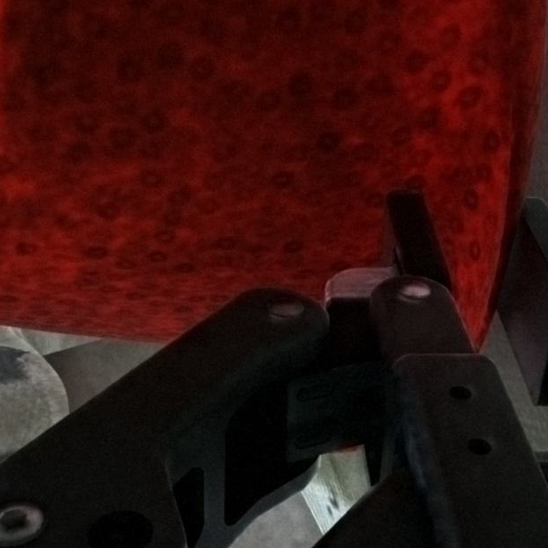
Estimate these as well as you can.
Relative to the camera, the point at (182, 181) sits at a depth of 173 mm.
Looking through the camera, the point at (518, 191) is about 149 mm away.
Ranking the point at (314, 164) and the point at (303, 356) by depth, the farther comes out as the point at (314, 164).
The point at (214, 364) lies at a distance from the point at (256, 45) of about 68 mm.
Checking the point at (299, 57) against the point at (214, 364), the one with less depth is the point at (214, 364).
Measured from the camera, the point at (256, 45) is 155 mm away.
